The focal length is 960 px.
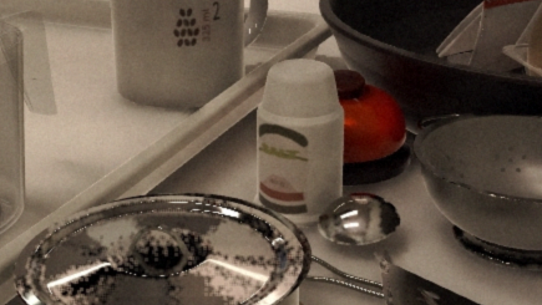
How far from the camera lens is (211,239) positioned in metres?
0.336

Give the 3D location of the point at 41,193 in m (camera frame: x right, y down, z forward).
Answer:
(-0.111, 0.020, 0.458)

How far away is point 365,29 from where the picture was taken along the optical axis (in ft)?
2.137

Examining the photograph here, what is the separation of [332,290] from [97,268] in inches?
4.30

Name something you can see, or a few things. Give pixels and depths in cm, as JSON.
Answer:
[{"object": "metal spatula", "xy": [399, 278], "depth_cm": 38.1}, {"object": "small gray bowl", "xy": [510, 159], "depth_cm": 45.7}, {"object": "silver ladle", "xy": [345, 213], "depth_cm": 41.1}, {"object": "mug", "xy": [182, 39], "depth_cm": 54.9}]

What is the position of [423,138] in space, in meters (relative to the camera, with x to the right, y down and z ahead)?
(0.067, -0.006, 0.427)

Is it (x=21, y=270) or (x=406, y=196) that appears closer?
(x=21, y=270)

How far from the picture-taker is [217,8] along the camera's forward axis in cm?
55.1

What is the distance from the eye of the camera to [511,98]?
45.8 centimetres

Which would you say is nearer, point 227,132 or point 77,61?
point 227,132

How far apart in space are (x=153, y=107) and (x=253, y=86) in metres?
0.072

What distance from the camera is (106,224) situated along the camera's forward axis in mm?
353

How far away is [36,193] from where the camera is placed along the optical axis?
458 mm

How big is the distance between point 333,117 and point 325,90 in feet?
0.042

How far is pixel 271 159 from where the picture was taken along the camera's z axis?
0.430 m

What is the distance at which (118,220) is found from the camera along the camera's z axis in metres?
0.356

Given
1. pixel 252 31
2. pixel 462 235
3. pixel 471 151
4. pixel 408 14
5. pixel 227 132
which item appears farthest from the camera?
pixel 408 14

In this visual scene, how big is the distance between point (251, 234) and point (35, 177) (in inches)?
6.78
